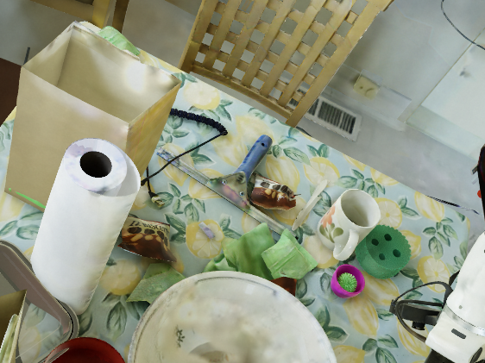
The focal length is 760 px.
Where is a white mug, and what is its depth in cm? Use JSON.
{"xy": [363, 215], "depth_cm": 142.5}
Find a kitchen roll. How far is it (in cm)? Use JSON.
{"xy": [91, 231], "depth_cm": 101.6}
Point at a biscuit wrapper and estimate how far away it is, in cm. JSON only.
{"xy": [141, 239], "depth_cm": 123.2}
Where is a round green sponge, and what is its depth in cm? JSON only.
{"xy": [393, 254], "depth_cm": 144.0}
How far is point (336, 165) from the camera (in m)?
1.546
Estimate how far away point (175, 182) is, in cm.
136.6
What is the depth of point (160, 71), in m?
1.109
